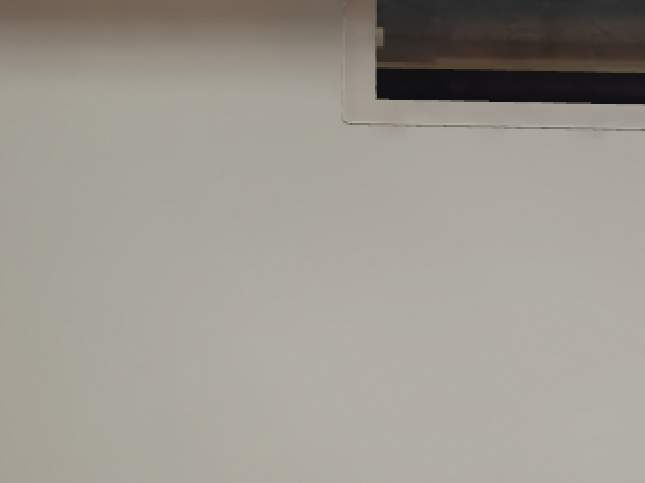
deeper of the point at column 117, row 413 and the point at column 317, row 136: point at column 317, row 136
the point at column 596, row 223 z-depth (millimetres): 421
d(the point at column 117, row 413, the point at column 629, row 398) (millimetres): 192
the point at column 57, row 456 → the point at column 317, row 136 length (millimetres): 172
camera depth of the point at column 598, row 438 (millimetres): 375
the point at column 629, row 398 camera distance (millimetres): 383
